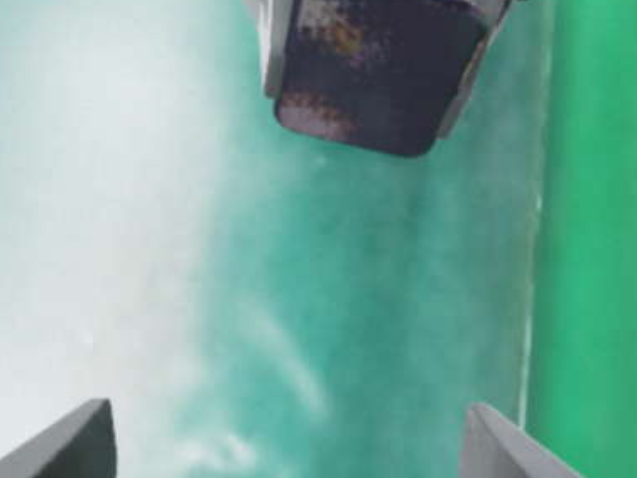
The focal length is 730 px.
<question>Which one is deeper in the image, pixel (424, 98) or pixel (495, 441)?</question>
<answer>pixel (424, 98)</answer>
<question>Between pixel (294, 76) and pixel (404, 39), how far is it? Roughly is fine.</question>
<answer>2 centimetres</answer>
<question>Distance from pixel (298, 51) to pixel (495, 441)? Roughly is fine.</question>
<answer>8 centimetres</answer>
